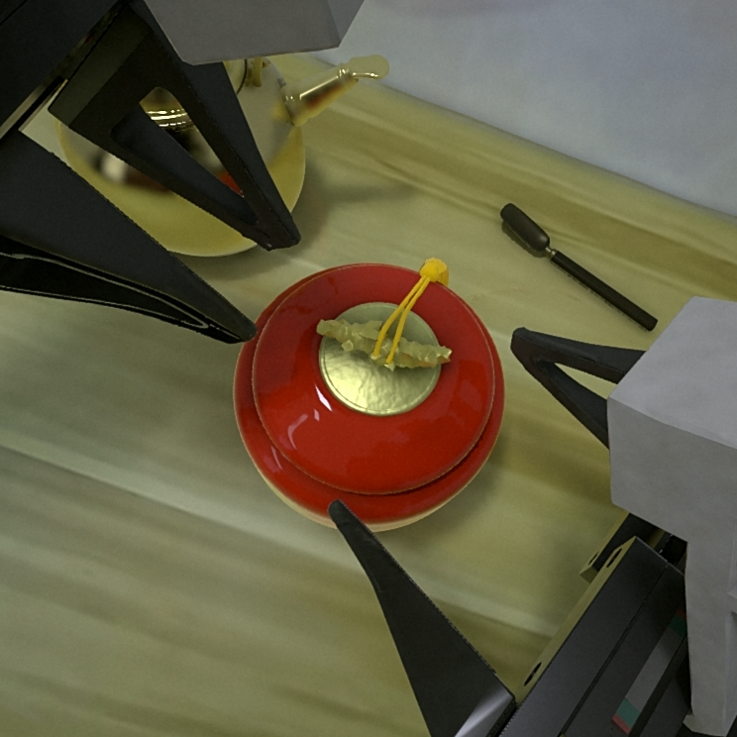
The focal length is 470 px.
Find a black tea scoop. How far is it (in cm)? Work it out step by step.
Pixel: (507, 212)
Endpoints: (501, 209), (651, 330)
Span in pixels = sqrt((651 - 501)**2 + (330 - 209)**2) = 193 px
Actual span ~ 14.4 cm
Depth = focal length * actual span / span in pixels = 470 * 14.4 / 193 = 35.1 cm
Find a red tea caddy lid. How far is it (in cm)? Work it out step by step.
Pixel: (395, 418)
Endpoints: (256, 408), (490, 350)
Span in pixels = sqrt((490 - 256)**2 + (408 - 350)**2) = 241 px
Actual span ~ 9.9 cm
Depth = focal length * actual span / span in pixels = 470 * 9.9 / 241 = 19.3 cm
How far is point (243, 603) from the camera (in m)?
0.249
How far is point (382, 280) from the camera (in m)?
0.204
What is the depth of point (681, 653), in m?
0.109
